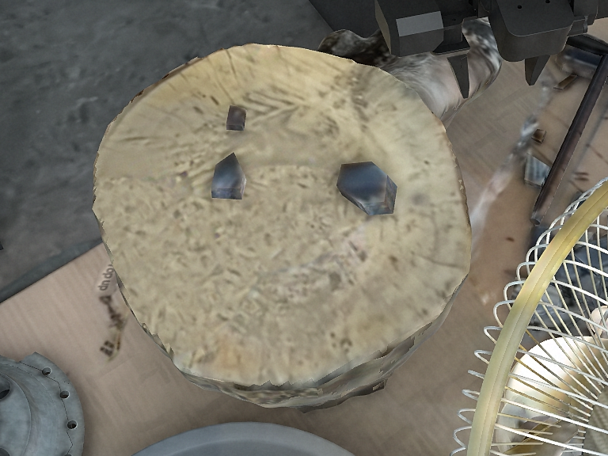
**How much distance separates the camera from the point at x=283, y=400?
Options: 1289 millimetres | 740 millimetres**
740 millimetres

**Estimate depth: the long dark bar at x=541, y=202.
Options: 1006 millimetres | 509 millimetres**
1006 millimetres

**Which is closer to the camera if you compare the point at x=555, y=423 and the point at x=68, y=295?
Options: the point at x=555, y=423 | the point at x=68, y=295**
the point at x=555, y=423

**Estimate how far from the lens the fan grille at x=553, y=422 is.
Options: 721 millimetres | 1481 millimetres**
721 millimetres

**Say how far the fan grille at x=553, y=422 is from the blue-grey angular chunk at x=232, y=188.
Options: 316 millimetres | 611 millimetres | 163 millimetres | 84 millimetres**
316 millimetres

**Guess how far the blue-grey angular chunk at x=232, y=188 is from the lens.
Options: 779 millimetres | 1559 millimetres | 3120 millimetres | 6242 millimetres**
779 millimetres

**Who's farther from the camera here, the point at x=113, y=446 or the point at x=244, y=178?
Options: the point at x=113, y=446 | the point at x=244, y=178**
the point at x=113, y=446

**How distant is the long dark bar at x=541, y=202 from the point at x=113, y=446?
Options: 511 millimetres | 319 millimetres | 199 millimetres**
511 millimetres

